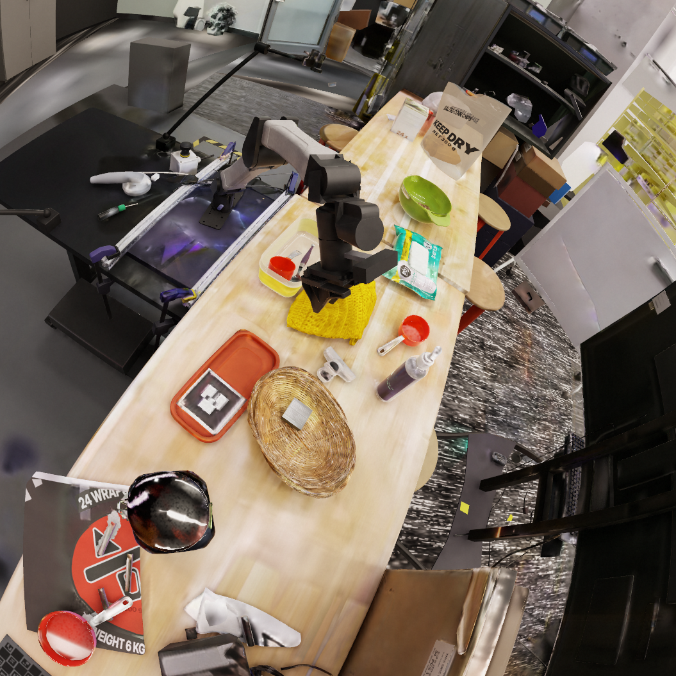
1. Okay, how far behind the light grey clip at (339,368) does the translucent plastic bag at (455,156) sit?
Around 61.1 centimetres.
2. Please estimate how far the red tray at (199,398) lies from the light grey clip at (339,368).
Around 28.6 centimetres.
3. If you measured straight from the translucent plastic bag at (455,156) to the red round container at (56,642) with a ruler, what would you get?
Around 189.4 centimetres.
